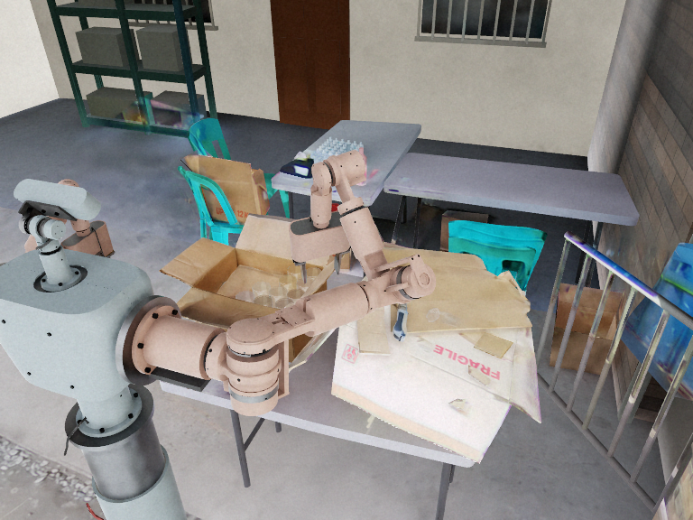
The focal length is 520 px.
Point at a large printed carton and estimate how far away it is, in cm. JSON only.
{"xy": [429, 395], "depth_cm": 130.8}
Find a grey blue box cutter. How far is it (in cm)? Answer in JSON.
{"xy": [402, 315], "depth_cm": 143.3}
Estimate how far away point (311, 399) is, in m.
1.545
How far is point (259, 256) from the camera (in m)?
1.851
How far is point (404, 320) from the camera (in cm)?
141.6
